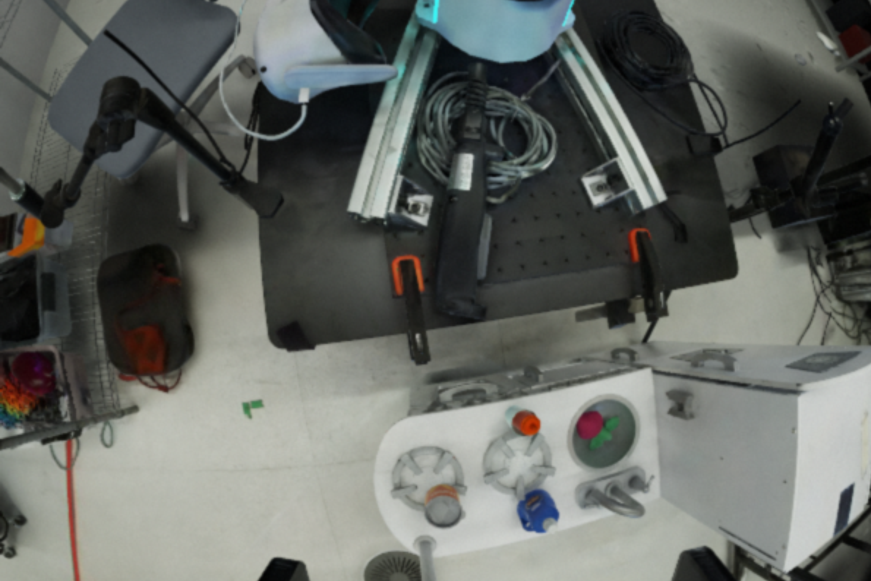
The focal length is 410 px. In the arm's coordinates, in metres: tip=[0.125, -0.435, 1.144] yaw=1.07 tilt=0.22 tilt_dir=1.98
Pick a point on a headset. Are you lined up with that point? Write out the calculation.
Headset: at (306, 10)
Where the gripper would land: (419, 346)
Offset right in the picture ~ -0.119 m
Offset up in the picture ~ 0.317 m
Picture right, in the arm's axes = (cos(yaw), sin(yaw)) = (cos(1.07), sin(1.07)) = (0.480, 0.877)
Picture up, in the arm's axes = (-sin(yaw), cos(yaw)) = (-0.877, 0.480)
Move = offset right * picture right + offset up * picture up = -0.119 * (0.480, 0.877) + 0.317 * (-0.877, 0.480) = (-0.335, 0.048) m
Goal = tip + move = (0.125, -0.435) + (-0.335, 0.048) = (-0.210, -0.387) m
Distance to move = sqrt((-0.335)**2 + 0.048**2) = 0.338 m
Lined up (within 0.02 m)? 0.338 >= 0.02, so no
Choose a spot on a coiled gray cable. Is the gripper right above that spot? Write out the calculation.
Coiled gray cable: at (533, 126)
Where the gripper would land: (419, 346)
Offset right in the picture ~ 0.107 m
Offset up in the picture ~ 0.274 m
Picture right, in the arm's axes = (cos(yaw), sin(yaw)) = (cos(1.07), sin(1.07)) = (0.480, 0.877)
Picture up, in the arm's axes = (-sin(yaw), cos(yaw)) = (-0.877, 0.480)
Move = offset right * picture right + offset up * picture up = 0.107 * (0.480, 0.877) + 0.274 * (-0.877, 0.480) = (-0.189, 0.225) m
Goal = tip + move = (0.125, -0.435) + (-0.189, 0.225) = (-0.064, -0.210) m
Distance to move = sqrt((-0.189)**2 + 0.225**2) = 0.294 m
Lined up (within 0.02 m)? 0.294 >= 0.02, so no
